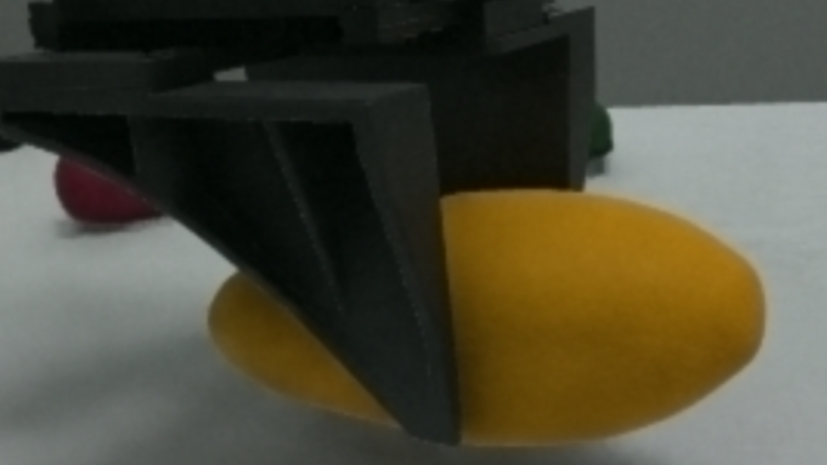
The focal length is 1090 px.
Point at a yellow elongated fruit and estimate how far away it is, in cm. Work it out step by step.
Pixel: (543, 299)
Edge pixels: (452, 324), (764, 295)
Span in the image = sqrt((764 - 452)^2 + (324 - 295)^2) = 313 px
Physical span: about 6.5 cm
Distance from the camera = focal length * physical span / span in the image = 1090 * 6.5 / 313 = 22.6 cm
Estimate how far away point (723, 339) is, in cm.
22.3
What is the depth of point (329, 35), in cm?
24.8
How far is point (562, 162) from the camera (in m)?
0.270
